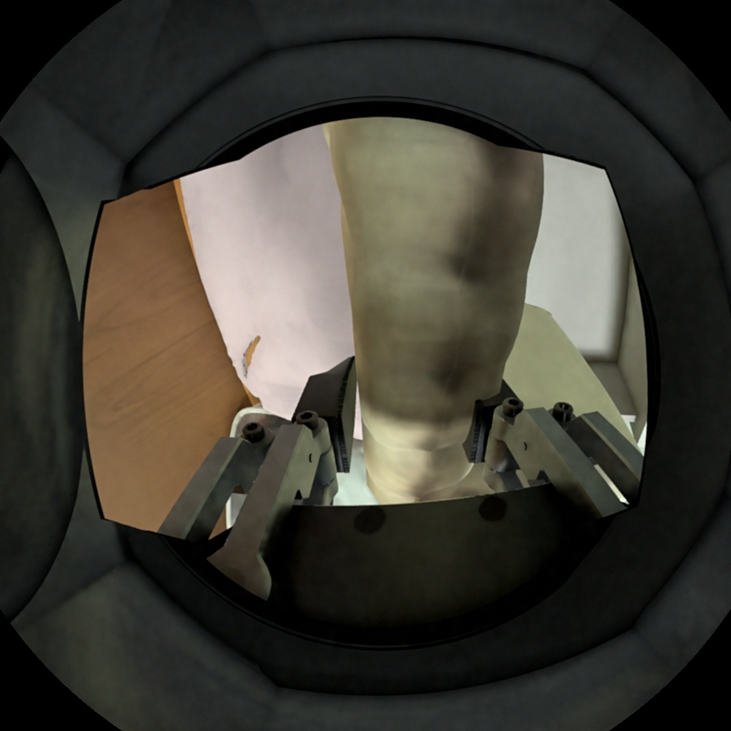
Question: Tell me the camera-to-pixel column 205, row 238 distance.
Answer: 0.497 m

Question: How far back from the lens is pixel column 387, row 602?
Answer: 0.030 m

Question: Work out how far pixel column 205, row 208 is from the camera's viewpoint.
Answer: 0.458 m

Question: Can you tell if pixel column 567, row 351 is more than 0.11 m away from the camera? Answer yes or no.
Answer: Yes

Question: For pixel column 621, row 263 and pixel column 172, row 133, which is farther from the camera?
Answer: Pixel column 621, row 263

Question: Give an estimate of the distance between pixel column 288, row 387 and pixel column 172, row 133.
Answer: 0.616 m

